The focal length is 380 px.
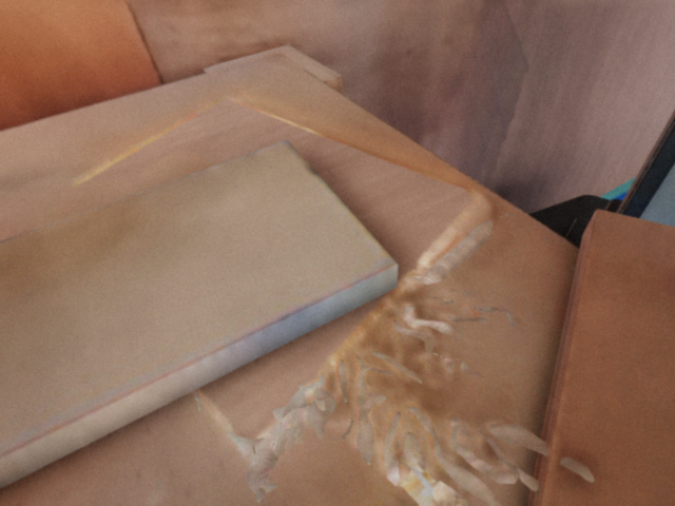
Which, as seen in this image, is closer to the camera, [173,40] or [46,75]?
[46,75]

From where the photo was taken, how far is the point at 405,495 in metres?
0.115

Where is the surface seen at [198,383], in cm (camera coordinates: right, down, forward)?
(-5.3, 5.0, 14.3)

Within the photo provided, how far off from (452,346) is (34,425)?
0.150 meters

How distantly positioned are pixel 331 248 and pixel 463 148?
634 mm

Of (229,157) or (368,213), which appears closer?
(368,213)

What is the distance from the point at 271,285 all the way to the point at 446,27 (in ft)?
1.768

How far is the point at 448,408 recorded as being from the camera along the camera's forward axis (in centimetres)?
13.2

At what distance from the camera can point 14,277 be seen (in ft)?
0.576

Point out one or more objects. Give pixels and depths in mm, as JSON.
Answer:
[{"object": "wooden offcut", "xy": [73, 347], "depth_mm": 145}]

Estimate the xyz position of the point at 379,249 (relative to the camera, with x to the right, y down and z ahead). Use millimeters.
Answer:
(18, -2, 166)

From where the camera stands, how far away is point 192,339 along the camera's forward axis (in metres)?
0.143

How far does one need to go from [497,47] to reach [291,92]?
45.3 centimetres

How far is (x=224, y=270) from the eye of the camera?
16.6 cm

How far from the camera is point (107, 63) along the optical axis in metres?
0.362

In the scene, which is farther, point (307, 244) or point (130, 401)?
point (307, 244)

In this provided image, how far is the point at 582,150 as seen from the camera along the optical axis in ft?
3.191

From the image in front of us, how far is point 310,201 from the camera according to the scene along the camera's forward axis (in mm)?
195
